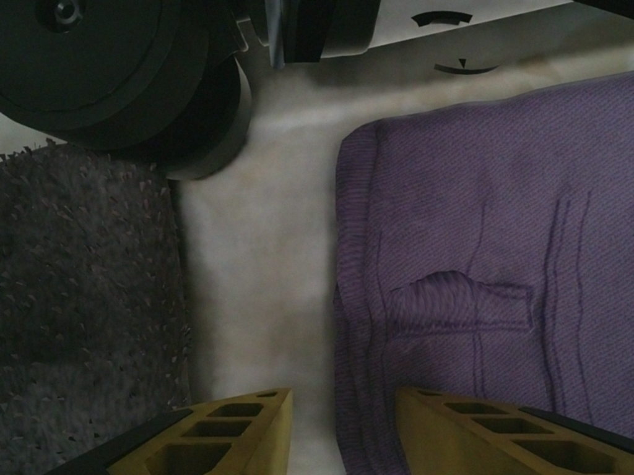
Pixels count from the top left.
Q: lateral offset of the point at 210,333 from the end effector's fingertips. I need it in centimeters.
5 left
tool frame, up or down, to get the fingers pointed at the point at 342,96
up
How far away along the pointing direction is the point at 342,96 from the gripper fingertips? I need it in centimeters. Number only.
1
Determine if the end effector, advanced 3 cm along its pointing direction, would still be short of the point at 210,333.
no
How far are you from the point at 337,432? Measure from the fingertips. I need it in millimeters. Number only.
16
